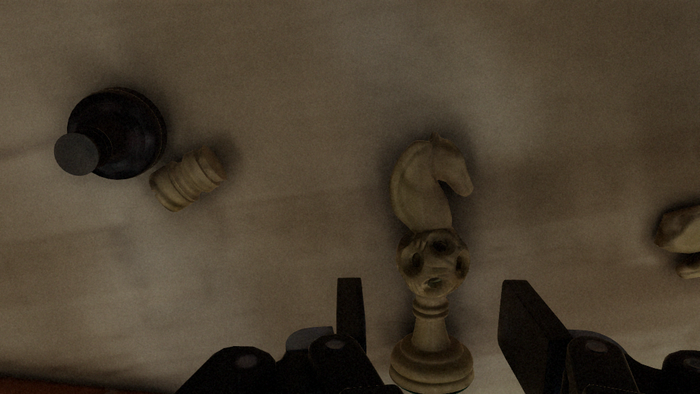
Straight-line distance, the spot at (x=491, y=46) to the broken black chessman at (x=137, y=135)?
[1] 0.074 meters
[2] 0.195 meters
[3] 0.120 meters
[3]
Straight-line distance, the spot at (x=512, y=243) to the spot at (x=407, y=0)?
[1] 0.095 meters
[2] 0.056 meters
[1]
Straight-line distance, the spot at (x=450, y=352) to the spot at (x=348, y=333)?
[1] 0.328 meters
[2] 0.159 meters
[3] 0.077 meters
[4] 0.037 meters
[3]
Straight-line distance, the spot at (x=613, y=22) to the spot at (x=569, y=181)?
[1] 0.027 meters
[2] 0.006 meters
[3] 0.013 meters
[4] 0.055 meters
[4]
Need depth of the spot at (x=348, y=333) from the camera.
[1] 0.413 meters
[2] 0.127 meters
[3] 0.279 meters
[4] 0.189 meters
[2]
I'd like the distance from the camera to the broken black chessman at (x=137, y=135).
[1] 0.060 meters
[2] 0.176 meters
[3] 0.123 meters
[4] 0.086 meters
[2]
Depth to the spot at (x=569, y=181), please.
[1] 0.107 meters
[2] 0.196 meters
[2]
Distance of the spot at (x=491, y=46) from the lens?
[1] 0.392 meters
[2] 0.182 meters
[2]
